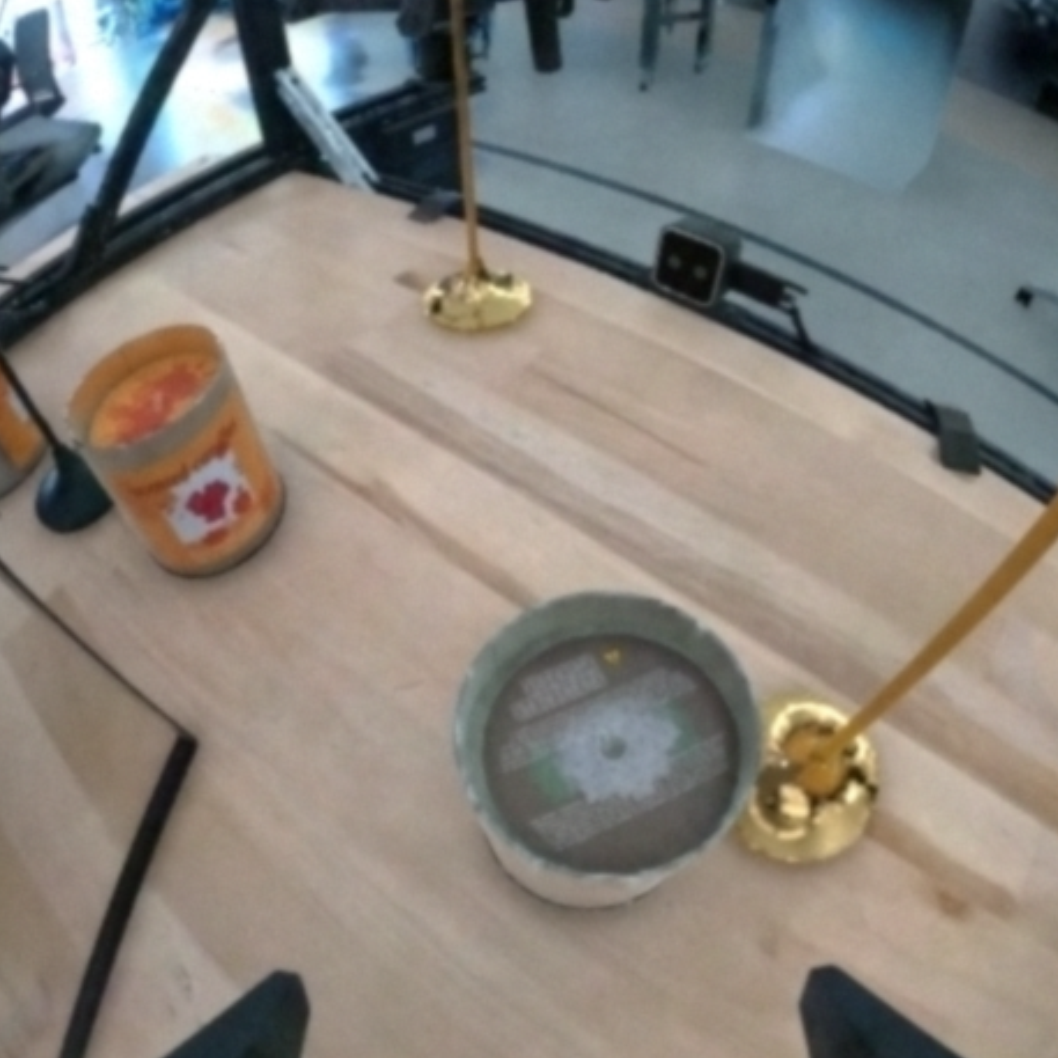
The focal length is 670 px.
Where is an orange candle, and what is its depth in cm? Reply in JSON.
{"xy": [228, 494], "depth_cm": 26.0}
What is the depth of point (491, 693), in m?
0.18
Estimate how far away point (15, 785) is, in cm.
22.1
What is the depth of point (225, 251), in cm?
46.3
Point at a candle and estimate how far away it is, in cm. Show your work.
Pixel: (480, 693)
Endpoints: (474, 808), (745, 673)
Size in pixels = √((745 - 474)² + (808 - 673)²) = 303 px
Actual size ≈ 7.8 cm
Depth = focal length · actual size / size in pixels = 670 · 7.8 / 303 = 17.2 cm
